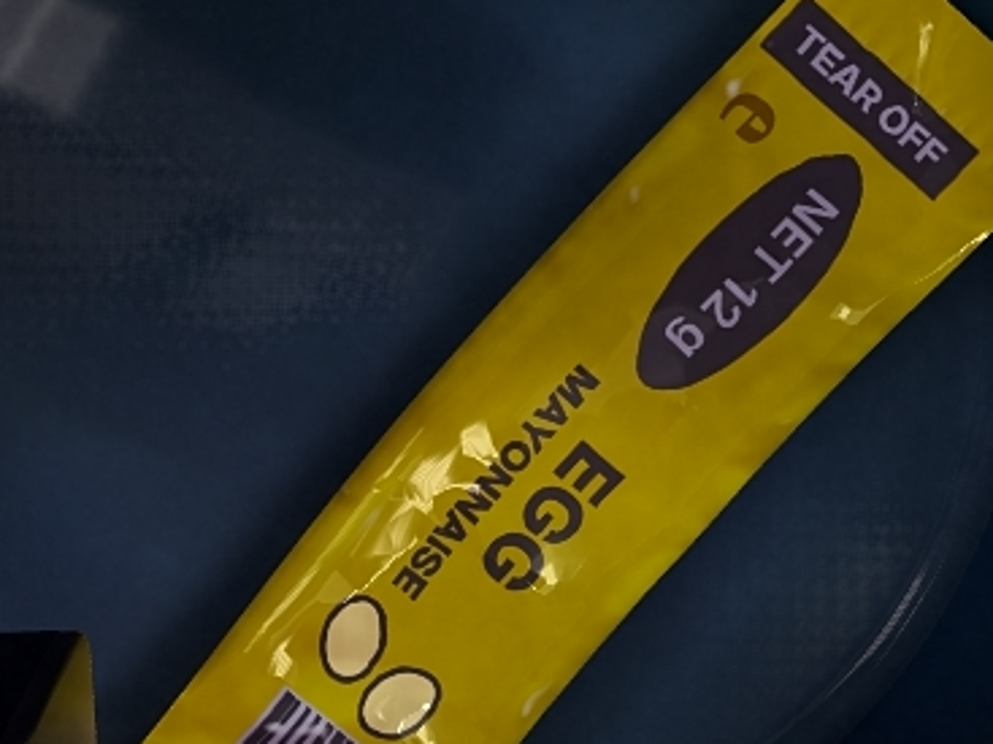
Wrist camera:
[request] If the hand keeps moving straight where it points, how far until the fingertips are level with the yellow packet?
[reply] roughly 5.5 cm
